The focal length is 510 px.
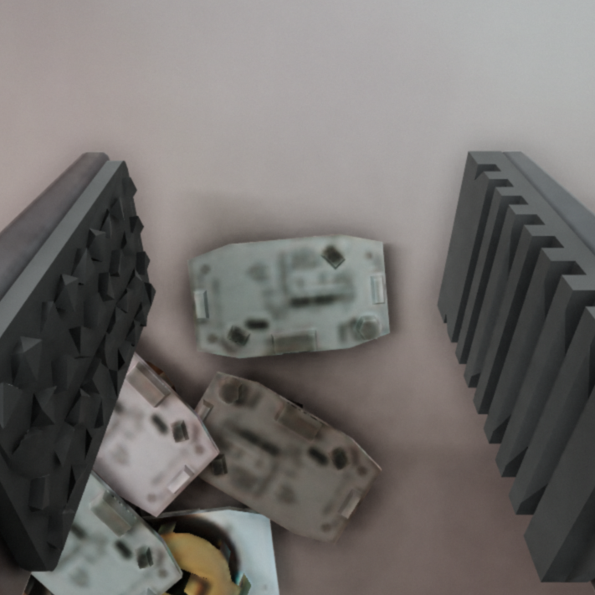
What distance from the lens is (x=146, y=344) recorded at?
86 mm

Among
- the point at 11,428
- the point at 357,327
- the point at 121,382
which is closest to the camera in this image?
the point at 11,428

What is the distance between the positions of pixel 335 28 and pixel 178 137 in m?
0.031

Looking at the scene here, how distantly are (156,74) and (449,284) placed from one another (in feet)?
0.185

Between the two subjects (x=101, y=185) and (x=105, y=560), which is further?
(x=105, y=560)

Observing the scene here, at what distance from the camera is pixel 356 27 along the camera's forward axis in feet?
0.262

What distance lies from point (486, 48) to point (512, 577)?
0.090m

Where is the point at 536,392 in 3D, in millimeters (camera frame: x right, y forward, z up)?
(21, 46, -8)

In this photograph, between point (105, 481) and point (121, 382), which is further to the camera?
point (105, 481)

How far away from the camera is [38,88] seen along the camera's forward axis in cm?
8.0

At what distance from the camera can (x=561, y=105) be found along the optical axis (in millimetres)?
82

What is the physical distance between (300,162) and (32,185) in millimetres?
44

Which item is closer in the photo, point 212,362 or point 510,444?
point 510,444

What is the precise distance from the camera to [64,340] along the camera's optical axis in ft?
0.151

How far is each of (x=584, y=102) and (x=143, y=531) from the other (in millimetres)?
98

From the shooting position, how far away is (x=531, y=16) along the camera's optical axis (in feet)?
0.263

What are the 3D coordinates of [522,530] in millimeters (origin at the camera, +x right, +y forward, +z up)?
(39, 92, -40)

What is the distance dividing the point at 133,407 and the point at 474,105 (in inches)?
2.88

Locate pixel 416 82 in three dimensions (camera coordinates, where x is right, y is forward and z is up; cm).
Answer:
(1.9, 8.1, 3.5)

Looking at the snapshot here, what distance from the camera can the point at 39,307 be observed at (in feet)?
0.136

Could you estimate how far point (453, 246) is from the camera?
68mm

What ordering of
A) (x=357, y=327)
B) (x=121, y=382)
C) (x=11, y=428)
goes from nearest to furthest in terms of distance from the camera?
(x=11, y=428) → (x=121, y=382) → (x=357, y=327)

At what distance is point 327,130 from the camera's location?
8.2cm
